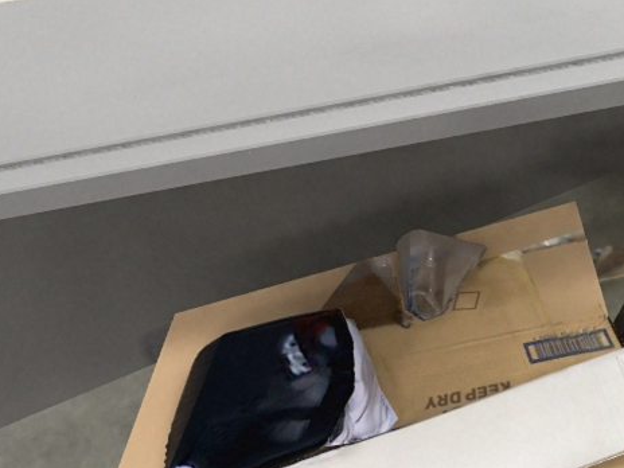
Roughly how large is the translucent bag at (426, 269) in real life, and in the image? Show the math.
Physical size ≈ 12.8 cm
Endpoints: (403, 305), (448, 236)
Size in the image = √((448 − 403)² + (305 − 236)²) = 82 px
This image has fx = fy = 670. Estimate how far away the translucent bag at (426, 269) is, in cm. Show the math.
Distance = focal length × physical size / size in the image = 670 × 12.8 / 82 = 104.6 cm
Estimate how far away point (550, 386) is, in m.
0.887
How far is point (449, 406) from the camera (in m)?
0.926
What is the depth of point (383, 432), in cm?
87.9
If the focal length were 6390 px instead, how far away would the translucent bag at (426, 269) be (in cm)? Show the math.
Distance = focal length × physical size / size in the image = 6390 × 12.8 / 82 = 997.5 cm
